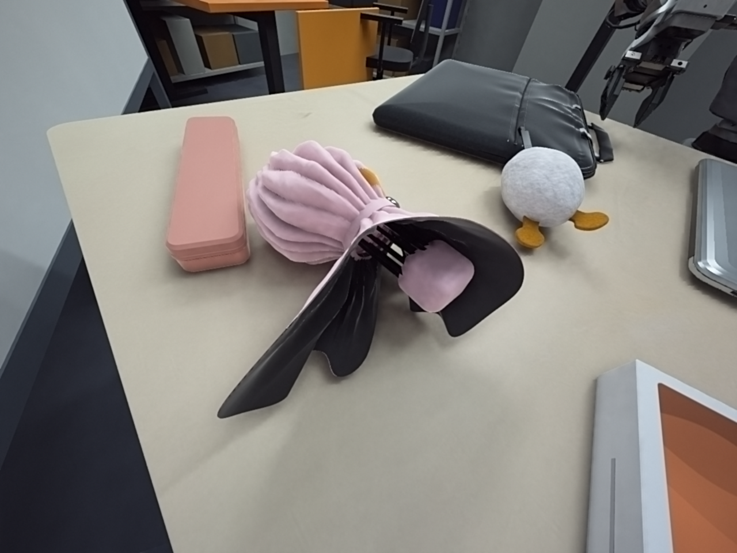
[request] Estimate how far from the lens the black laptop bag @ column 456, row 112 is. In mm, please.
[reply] ~355 mm.
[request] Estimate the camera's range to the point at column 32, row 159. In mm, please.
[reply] ~433 mm.
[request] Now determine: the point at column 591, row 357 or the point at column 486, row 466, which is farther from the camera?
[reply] The point at column 591, row 357.
